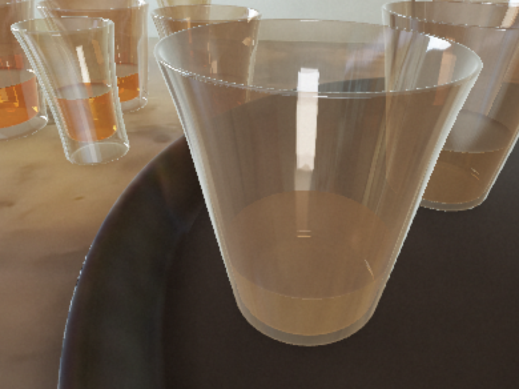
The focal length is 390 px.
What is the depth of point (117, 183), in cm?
19.9
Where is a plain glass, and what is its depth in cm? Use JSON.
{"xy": [309, 109], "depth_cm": 6.6}
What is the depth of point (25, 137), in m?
0.240
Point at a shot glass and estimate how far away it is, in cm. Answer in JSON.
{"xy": [87, 96], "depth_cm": 19.4}
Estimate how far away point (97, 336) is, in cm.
9.7
